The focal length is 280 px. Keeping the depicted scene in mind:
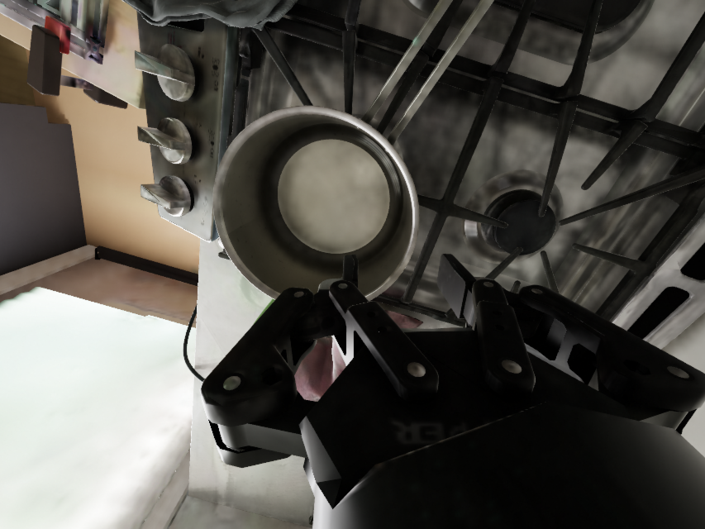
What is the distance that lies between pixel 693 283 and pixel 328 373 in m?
0.45

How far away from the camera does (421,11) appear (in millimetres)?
309

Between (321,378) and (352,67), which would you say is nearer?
(352,67)

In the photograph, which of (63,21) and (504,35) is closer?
(504,35)

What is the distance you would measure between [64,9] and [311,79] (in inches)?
16.30

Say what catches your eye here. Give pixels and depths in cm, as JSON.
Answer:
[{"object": "range knob", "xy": [178, 138], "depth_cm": 32.6}, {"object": "steel pot", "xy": [297, 182], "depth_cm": 31.7}]

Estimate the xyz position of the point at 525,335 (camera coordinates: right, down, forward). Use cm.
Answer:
(7.7, 3.2, 12.3)

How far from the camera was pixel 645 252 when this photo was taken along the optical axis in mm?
325

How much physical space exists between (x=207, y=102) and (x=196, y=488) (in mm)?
853

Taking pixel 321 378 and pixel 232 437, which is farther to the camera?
pixel 321 378

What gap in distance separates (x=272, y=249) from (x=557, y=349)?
26.9cm

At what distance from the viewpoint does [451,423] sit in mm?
66

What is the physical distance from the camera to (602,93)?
0.32m

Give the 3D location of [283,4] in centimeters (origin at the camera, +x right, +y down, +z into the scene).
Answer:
(-6.1, -22.9, 24.8)

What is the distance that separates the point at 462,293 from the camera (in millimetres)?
137

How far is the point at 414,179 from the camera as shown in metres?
0.38

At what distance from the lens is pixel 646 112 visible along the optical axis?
0.872 ft

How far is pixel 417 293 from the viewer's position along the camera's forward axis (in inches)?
16.18
